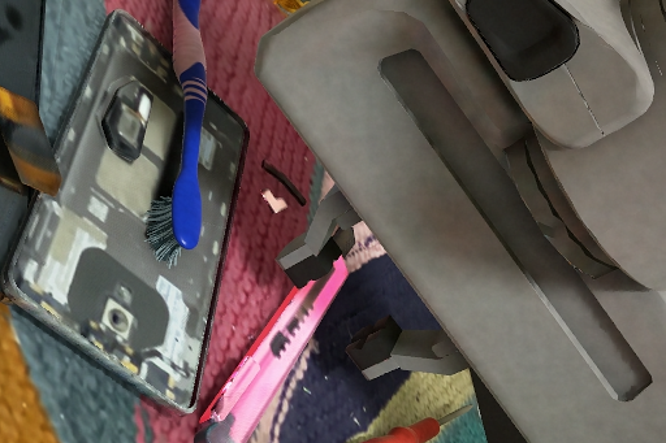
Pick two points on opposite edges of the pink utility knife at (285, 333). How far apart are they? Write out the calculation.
Physical size ≈ 1.8 cm
Edge pixels: (268, 322), (305, 345)
Apparent size = √((305 − 268)² + (345 − 322)²) = 44 px
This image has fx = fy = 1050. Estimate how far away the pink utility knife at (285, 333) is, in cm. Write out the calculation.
Distance = focal length × physical size / apparent size = 1050 × 1.8 / 44 = 43.0 cm
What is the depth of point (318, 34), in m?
0.34
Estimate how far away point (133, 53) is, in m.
0.42
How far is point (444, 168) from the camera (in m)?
0.34
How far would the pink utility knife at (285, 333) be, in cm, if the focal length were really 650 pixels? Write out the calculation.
Distance = focal length × physical size / apparent size = 650 × 1.8 / 44 = 26.6 cm
